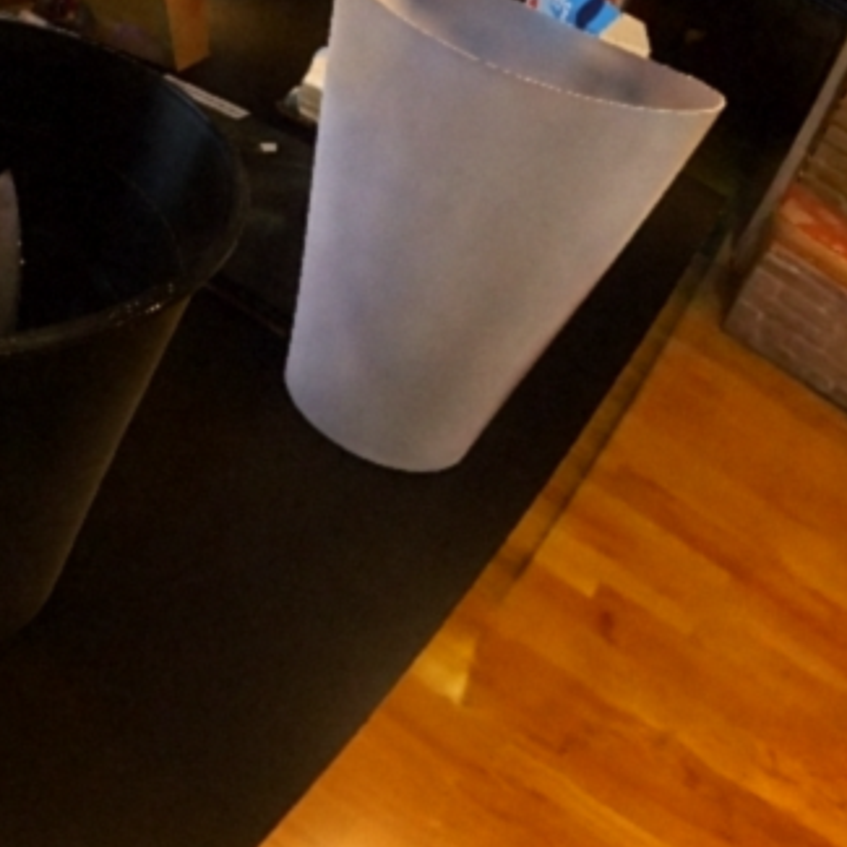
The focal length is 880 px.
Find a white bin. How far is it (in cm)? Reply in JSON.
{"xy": [410, 337], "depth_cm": 55.6}
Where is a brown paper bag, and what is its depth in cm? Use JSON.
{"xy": [136, 3], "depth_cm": 106.7}
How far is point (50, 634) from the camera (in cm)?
45.1
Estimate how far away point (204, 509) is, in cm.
55.8
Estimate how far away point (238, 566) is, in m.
0.528
